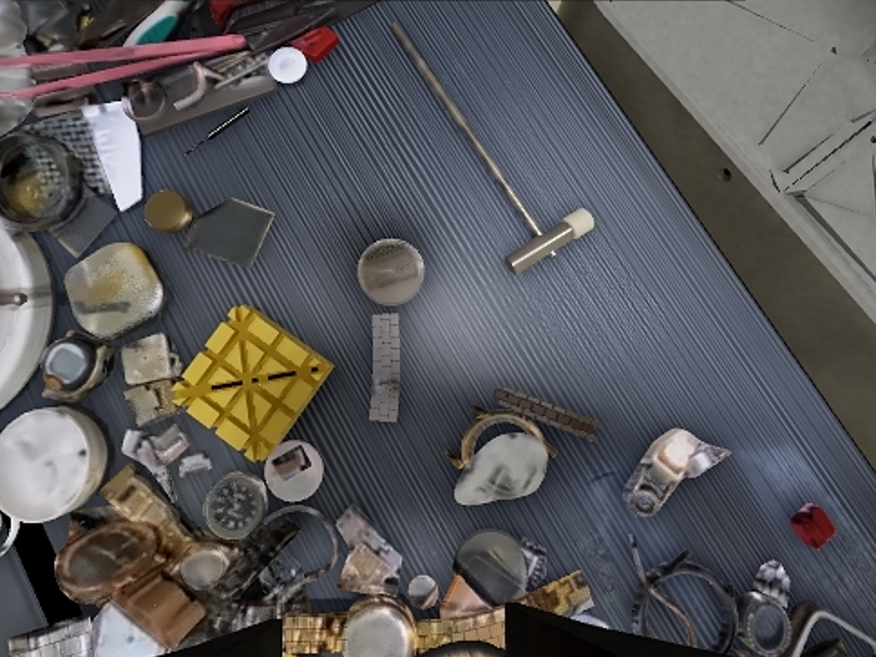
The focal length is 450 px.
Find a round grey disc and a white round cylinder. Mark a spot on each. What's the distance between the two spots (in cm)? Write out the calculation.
Round grey disc: pixel (399, 265), depth ~ 21.3 cm
White round cylinder: pixel (47, 467), depth ~ 19.5 cm
Gap across the image ~ 17.7 cm
Depth gap = 21.3 - 19.5 = 1.8 cm
Total distance = sqrt(gap across the image**2 + depth gap**2) = sqrt(17.7**2 + 1.8**2) = 17.8 cm
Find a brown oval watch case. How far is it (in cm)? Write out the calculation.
Location: (98, 560)
Opposite edges: (81, 534), (184, 637)
Apparent size = sqrt((184 - 81)**2 + (637 - 534)**2) = 146 px
Actual size ~ 6.0 cm
Depth = focal length * actual size / apparent size = 450 * 6.0 / 146 = 18.5 cm
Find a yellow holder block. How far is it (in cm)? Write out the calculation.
Location: (281, 371)
Opposite edges: (217, 427), (288, 333)
Apparent size = sqrt((288 - 217)**2 + (427 - 333)**2) = 118 px
Actual size ~ 5.1 cm
Depth = focal length * actual size / apparent size = 450 * 5.1 / 118 = 19.4 cm
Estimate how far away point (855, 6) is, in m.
0.26
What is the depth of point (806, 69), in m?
0.25
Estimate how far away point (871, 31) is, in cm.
25.4
